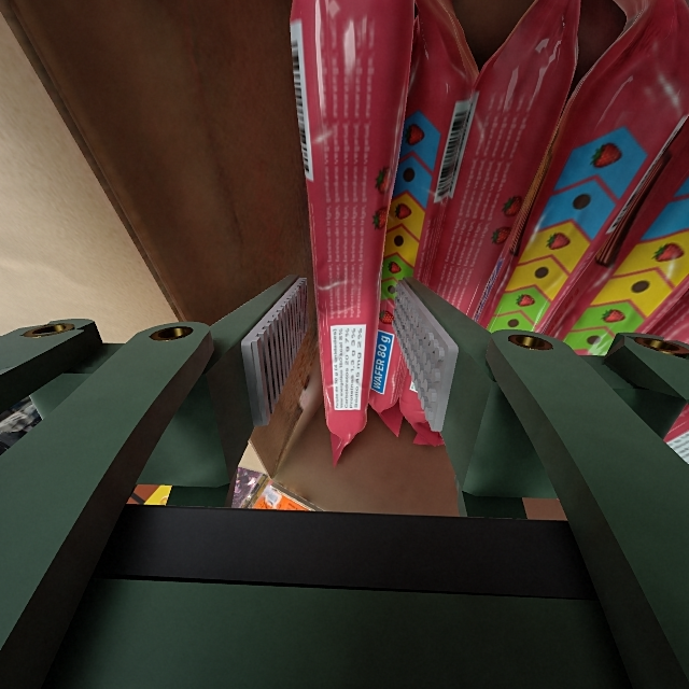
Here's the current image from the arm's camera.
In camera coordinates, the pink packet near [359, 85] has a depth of 0.064 metres.
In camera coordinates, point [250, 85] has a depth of 0.084 metres.
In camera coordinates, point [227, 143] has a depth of 0.083 metres.
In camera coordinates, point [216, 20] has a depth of 0.070 metres.
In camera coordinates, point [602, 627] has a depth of 0.016 metres.
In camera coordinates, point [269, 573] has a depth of 0.019 metres.
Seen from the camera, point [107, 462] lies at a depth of 0.021 metres.
